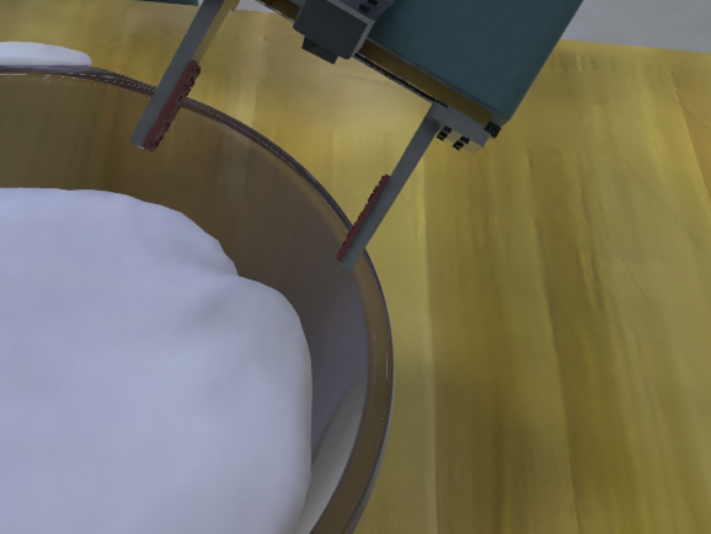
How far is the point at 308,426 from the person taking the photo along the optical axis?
507mm

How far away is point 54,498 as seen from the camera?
0.452 metres

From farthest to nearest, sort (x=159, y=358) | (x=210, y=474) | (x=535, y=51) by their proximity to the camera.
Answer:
(x=159, y=358)
(x=210, y=474)
(x=535, y=51)

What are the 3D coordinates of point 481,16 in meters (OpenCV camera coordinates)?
(0.049, -0.096, 0.394)

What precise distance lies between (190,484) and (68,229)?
18.0 cm

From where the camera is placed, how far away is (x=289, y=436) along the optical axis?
1.597 feet

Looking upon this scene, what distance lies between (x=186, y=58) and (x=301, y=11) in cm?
6.4

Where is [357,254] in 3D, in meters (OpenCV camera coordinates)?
(0.001, -0.005, 0.411)

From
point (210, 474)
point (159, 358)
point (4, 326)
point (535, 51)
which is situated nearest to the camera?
point (535, 51)

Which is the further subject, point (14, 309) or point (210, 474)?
point (14, 309)

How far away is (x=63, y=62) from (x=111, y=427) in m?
0.220

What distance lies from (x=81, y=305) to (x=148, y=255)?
1.70 inches

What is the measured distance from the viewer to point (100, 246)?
54.5 cm

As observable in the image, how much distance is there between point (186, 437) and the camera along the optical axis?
46.0 centimetres

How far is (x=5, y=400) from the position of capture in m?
0.491

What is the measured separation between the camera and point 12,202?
581 millimetres

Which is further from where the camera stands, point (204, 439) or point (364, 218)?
point (204, 439)

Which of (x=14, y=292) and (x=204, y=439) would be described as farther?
(x=14, y=292)

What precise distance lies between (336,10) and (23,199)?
290 millimetres

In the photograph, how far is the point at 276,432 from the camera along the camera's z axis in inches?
18.97

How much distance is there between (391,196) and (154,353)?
15.1 cm

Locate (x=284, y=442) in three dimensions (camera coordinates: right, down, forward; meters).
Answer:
(-0.033, 0.082, 0.483)

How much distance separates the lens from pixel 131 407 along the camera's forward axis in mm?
475
